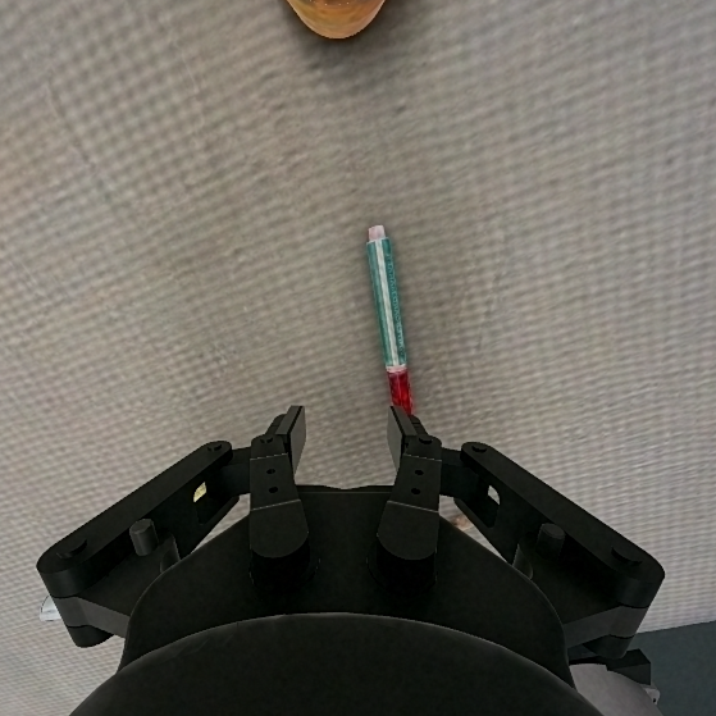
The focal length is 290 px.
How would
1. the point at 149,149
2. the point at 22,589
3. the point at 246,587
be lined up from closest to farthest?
the point at 246,587 < the point at 149,149 < the point at 22,589

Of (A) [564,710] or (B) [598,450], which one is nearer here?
(A) [564,710]

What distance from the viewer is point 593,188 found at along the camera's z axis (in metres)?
0.226

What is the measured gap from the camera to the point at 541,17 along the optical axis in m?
0.209

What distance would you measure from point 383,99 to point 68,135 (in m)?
0.207

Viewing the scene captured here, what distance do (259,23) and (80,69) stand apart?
4.55 inches

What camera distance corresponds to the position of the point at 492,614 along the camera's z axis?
4.7 centimetres

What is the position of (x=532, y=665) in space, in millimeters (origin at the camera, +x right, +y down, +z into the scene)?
(17, 31, 25)

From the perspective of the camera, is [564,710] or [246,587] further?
[246,587]

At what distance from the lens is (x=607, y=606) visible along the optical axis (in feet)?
0.182

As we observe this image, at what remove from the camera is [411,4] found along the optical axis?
0.670 ft

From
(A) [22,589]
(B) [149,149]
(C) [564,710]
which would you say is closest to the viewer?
(C) [564,710]

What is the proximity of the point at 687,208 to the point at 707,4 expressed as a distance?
103 millimetres

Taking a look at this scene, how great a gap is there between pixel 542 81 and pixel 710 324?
21.6 cm

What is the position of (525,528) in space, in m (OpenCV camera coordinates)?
(0.046, 0.050, 0.077)

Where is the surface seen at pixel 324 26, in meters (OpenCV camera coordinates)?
(-0.021, -0.171, 0.185)

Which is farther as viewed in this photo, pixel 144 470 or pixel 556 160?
pixel 144 470

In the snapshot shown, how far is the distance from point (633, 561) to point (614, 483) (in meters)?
0.294

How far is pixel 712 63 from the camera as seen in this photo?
21.7 centimetres

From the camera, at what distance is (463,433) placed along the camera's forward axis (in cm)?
25.6

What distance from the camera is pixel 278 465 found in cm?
8.2

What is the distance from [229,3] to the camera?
19.9cm

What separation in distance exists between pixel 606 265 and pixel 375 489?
0.252m
